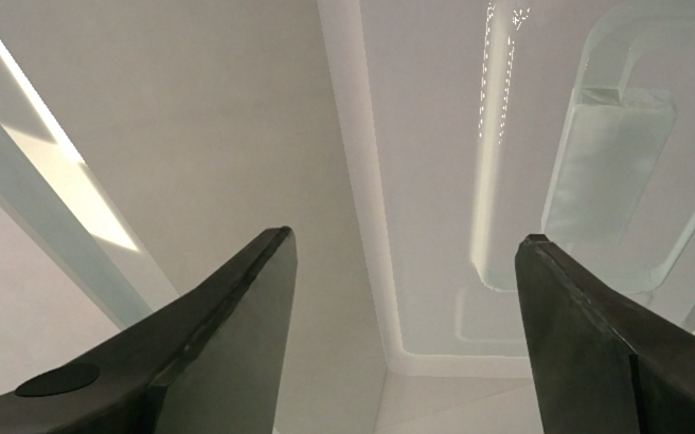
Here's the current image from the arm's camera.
Query: Find the depth of the spot at <105, 415>.
Result: Around 6.7 cm
Query: Find the depth of the spot at <545, 277>.
Result: Around 12.0 cm
Query: Find the depth of the spot at <16, 396>.
Result: Around 7.5 cm
Query: Find the depth of the spot at <231, 400>.
Result: Around 10.2 cm
Query: Find the depth of the spot at <257, 290>.
Result: Around 11.6 cm
